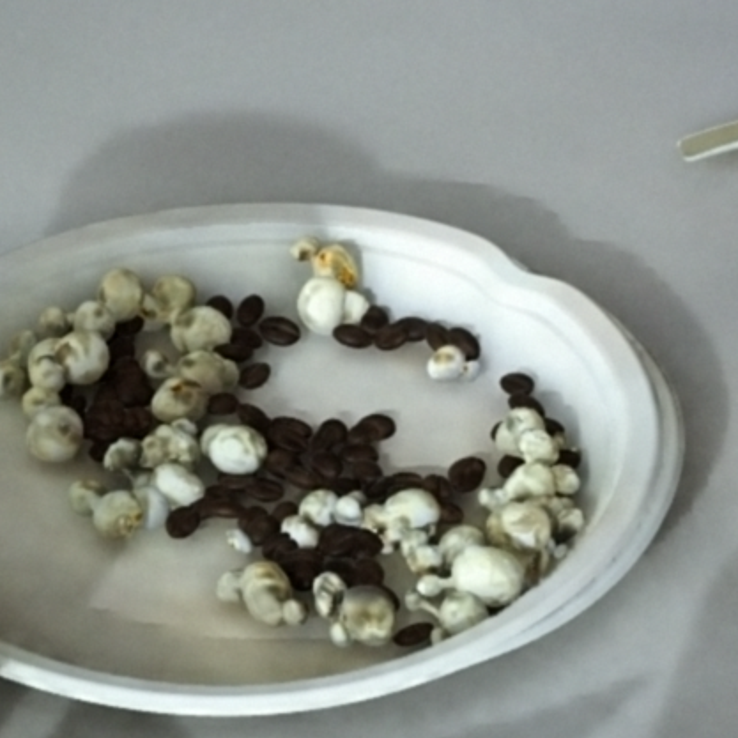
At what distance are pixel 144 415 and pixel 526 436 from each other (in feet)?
0.341

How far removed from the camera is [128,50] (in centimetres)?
122.0

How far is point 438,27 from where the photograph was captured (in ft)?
4.035

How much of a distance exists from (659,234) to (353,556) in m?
0.181

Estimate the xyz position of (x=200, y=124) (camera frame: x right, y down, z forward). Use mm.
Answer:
(-50, -73, 1182)

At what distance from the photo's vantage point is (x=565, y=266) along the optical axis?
3.655ft

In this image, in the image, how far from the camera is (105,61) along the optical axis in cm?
121.5

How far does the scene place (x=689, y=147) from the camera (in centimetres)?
116.2

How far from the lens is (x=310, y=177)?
1.156 m

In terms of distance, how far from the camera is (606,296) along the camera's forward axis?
1.101 m

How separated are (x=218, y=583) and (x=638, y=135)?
0.841 feet

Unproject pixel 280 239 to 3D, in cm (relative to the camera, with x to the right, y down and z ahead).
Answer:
(-2.4, -3.6, 109.7)

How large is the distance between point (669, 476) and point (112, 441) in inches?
5.83

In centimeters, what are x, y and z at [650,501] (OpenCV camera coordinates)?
(7.0, 3.3, 98.5)

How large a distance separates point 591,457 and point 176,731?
146mm

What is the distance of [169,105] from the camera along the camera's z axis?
1.192 meters

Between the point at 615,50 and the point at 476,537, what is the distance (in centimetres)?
26.9

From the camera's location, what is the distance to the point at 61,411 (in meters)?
1.032
